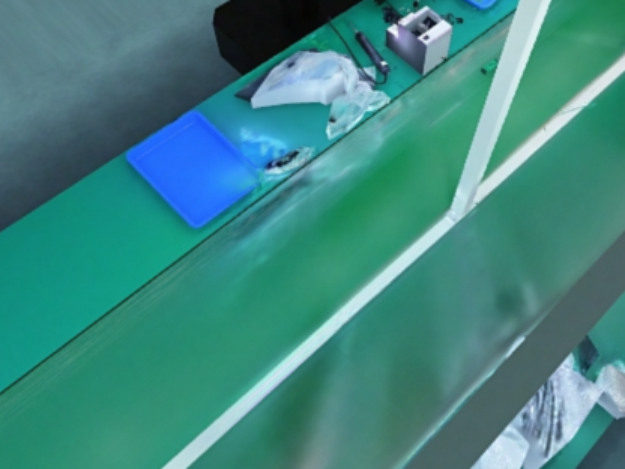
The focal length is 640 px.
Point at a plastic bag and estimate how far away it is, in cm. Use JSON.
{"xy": [304, 69], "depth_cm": 200.0}
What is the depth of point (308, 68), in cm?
199.9
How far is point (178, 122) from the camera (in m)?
1.956
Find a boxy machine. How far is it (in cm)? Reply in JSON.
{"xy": [416, 44], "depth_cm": 206.7}
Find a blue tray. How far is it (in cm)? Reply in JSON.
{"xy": [197, 196], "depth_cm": 187.3}
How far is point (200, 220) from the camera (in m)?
1.837
